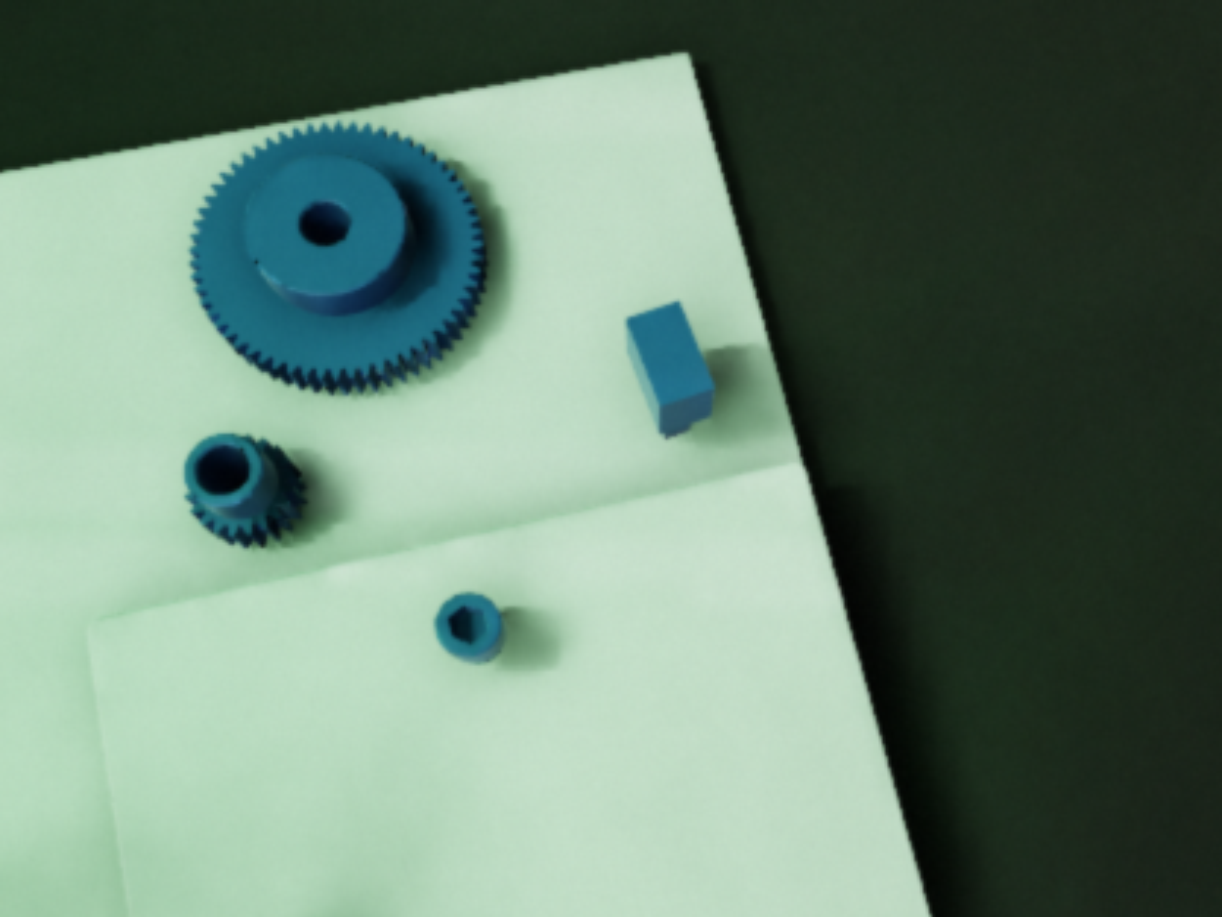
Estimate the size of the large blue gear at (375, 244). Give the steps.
True size ~ 6.2 cm
Edge pixels: (208, 311), (474, 205)
Apparent size = sqrt((474 - 208)**2 + (311 - 205)**2) = 286 px
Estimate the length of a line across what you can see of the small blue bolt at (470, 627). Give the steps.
True size ~ 1.4 cm
Edge pixels: (445, 602), (497, 654)
Apparent size = sqrt((497 - 445)**2 + (654 - 602)**2) = 74 px
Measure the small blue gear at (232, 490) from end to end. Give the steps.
True size ~ 2.3 cm
Edge pixels: (187, 490), (304, 490)
Apparent size = 304 - 187 = 117 px
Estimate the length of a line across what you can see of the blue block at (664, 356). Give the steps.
True size ~ 2.6 cm
Edge pixels: (646, 310), (692, 424)
Apparent size = sqrt((692 - 646)**2 + (424 - 310)**2) = 123 px
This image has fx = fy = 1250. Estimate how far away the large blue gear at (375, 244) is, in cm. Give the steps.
Distance from the camera = focal length * true size / apparent size = 1250 * 6.2 / 286 = 27.1 cm
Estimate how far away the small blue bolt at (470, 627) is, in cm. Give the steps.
Distance from the camera = focal length * true size / apparent size = 1250 * 1.4 / 74 = 23.6 cm
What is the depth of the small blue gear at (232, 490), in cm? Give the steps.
Distance from the camera = focal length * true size / apparent size = 1250 * 2.3 / 117 = 24.6 cm
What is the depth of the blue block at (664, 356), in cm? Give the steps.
Distance from the camera = focal length * true size / apparent size = 1250 * 2.6 / 123 = 26.4 cm
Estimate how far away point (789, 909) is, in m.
0.248
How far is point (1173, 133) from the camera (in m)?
0.319
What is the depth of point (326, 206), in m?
0.268
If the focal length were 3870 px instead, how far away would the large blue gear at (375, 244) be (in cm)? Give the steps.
Distance from the camera = focal length * true size / apparent size = 3870 * 6.2 / 286 = 83.9 cm
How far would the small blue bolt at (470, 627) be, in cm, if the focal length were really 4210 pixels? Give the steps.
Distance from the camera = focal length * true size / apparent size = 4210 * 1.4 / 74 = 79.6 cm
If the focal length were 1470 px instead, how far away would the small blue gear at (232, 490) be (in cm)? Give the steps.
Distance from the camera = focal length * true size / apparent size = 1470 * 2.3 / 117 = 28.9 cm
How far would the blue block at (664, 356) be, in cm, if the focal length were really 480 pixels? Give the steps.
Distance from the camera = focal length * true size / apparent size = 480 * 2.6 / 123 = 10.1 cm
